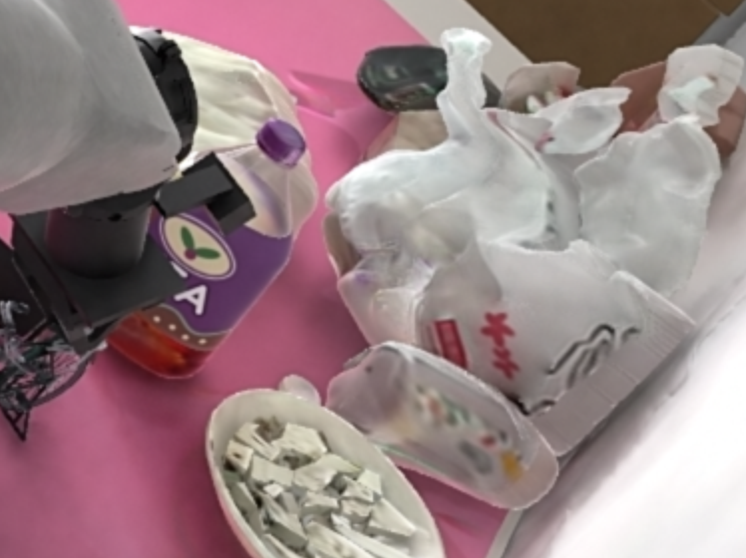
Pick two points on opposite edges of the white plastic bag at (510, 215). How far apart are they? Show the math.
Physical size: about 28.8 cm
Edges: (397, 149), (696, 325)
Apparent size = sqrt((696 - 397)^2 + (325 - 149)^2) = 347 px
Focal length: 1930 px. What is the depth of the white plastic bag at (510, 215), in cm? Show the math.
Distance = focal length * physical size / apparent size = 1930 * 28.8 / 347 = 160.2 cm
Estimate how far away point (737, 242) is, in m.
1.776
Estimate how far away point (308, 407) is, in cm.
143.3
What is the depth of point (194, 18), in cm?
183.9
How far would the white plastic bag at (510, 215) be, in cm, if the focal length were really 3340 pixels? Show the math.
Distance = focal length * physical size / apparent size = 3340 * 28.8 / 347 = 277.2 cm
